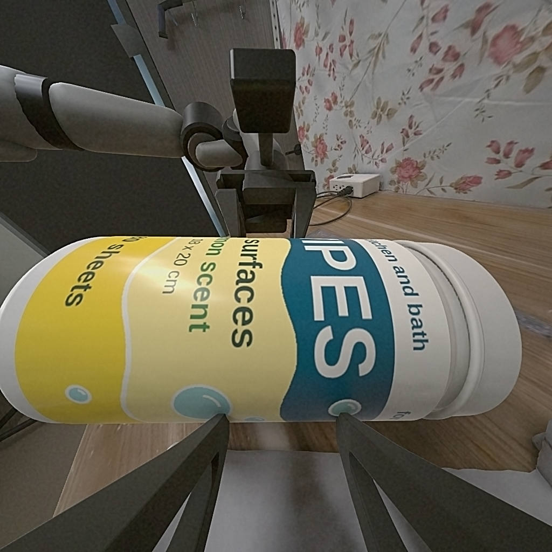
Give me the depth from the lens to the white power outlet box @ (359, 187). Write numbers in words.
Four hundred ninety-nine millimetres.

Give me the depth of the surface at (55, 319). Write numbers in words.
Sixty-six millimetres.

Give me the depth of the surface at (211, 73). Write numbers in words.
One thousand one hundred seventy-five millimetres.

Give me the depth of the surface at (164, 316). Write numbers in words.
Sixty-seven millimetres.

